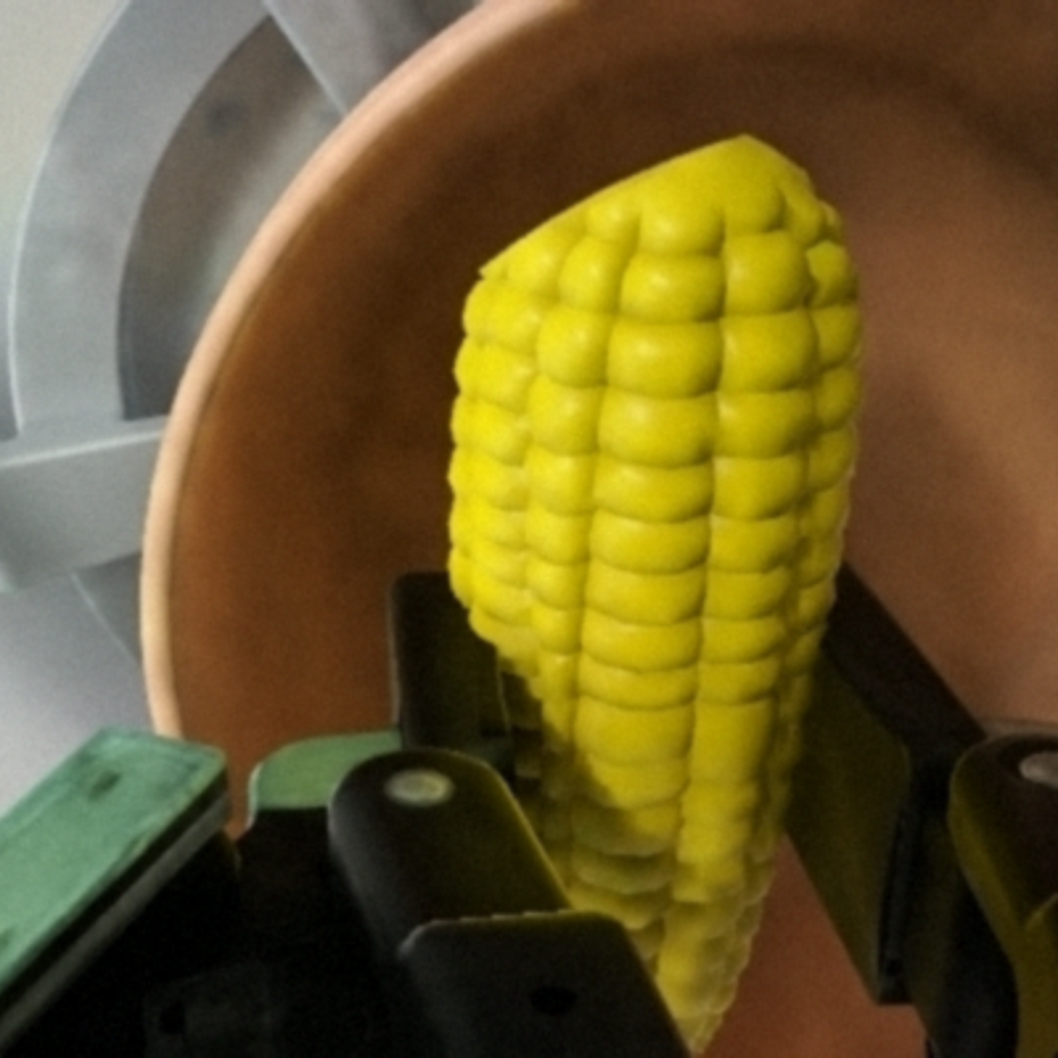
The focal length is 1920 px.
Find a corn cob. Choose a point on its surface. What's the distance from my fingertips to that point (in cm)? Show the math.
Where the fingertips would meet: at (617, 657), depth ≈ 17.2 cm
Corn cob: at (689, 654), depth ≈ 14.5 cm
Forward = object depth - fingertip depth = 14.5 - 17.2 = -2.7 cm
Right of the fingertips ≈ 0.1 cm
Down from the fingertips ≈ -0.2 cm
Total distance = sqrt(forward^2 + right^2 + down^2) = sqrt((-2.7)^2 + 0.1^2 + (-0.2)^2) = 2.7 cm
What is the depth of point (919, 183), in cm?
19.5
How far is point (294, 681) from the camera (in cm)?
20.2
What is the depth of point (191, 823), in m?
0.118
